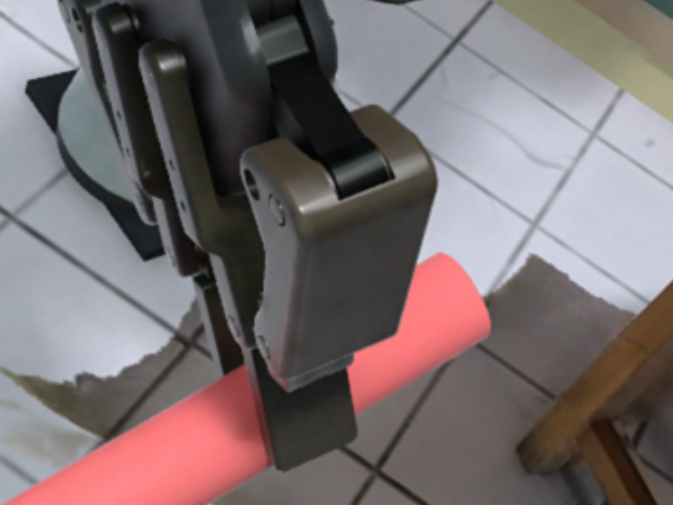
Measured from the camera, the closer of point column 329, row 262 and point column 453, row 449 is point column 329, row 262.
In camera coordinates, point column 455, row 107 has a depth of 1.118 m.
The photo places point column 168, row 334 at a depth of 0.865 m.
